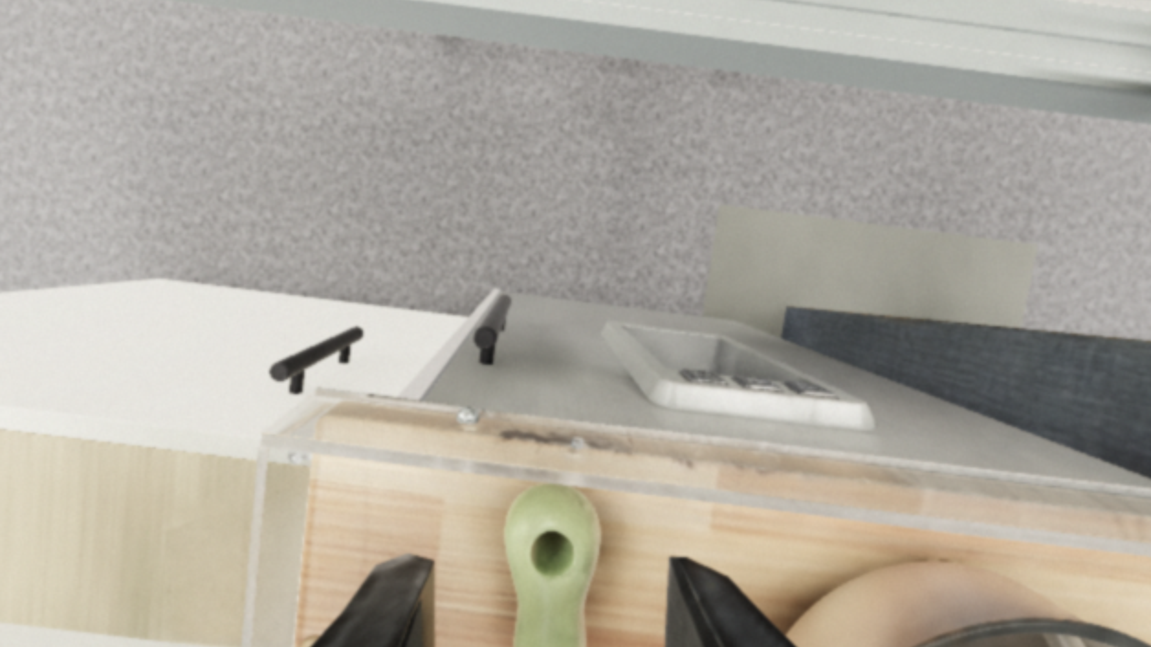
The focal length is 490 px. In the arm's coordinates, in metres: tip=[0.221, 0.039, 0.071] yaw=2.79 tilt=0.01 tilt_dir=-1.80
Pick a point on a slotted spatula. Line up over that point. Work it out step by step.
Slotted spatula: pixel (548, 525)
Spot straight below the gripper: (550, 585)
Error right in the image ~ 0.000 m
Error up in the image ~ 0.013 m
Image right, in the arm's axes = (cos(yaw), sin(yaw)) = (cos(2.79), sin(2.79)) = (-0.939, 0.344)
Image up, in the arm's axes = (-sin(yaw), cos(yaw)) = (-0.344, -0.939)
Move = error right * image right + error up * image up = 0.000 * (-0.939, 0.344) + 0.013 * (-0.344, -0.939) = (-0.004, -0.012) m
Goal = tip + move = (0.221, 0.039) + (-0.004, -0.012) = (0.217, 0.027) m
Length of the move = sqrt((-0.004)**2 + (-0.012)**2) = 0.013 m
Lined up before the move (within 0.02 m)? 0.013 < 0.02, so yes
